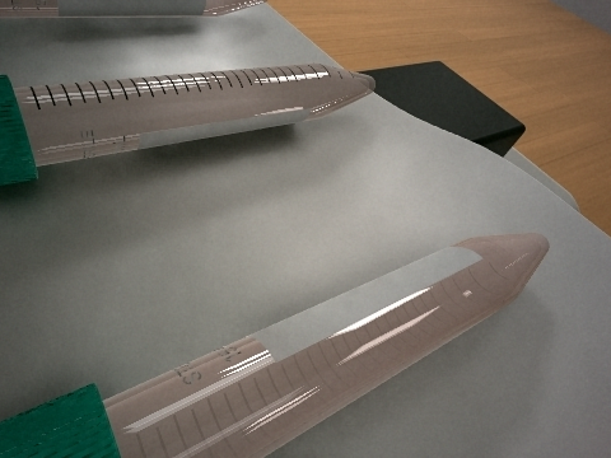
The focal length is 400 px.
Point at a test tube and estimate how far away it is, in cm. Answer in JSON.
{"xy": [196, 412], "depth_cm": 5.2}
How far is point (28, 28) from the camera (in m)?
0.133
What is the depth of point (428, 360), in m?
0.085
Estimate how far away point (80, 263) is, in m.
0.083
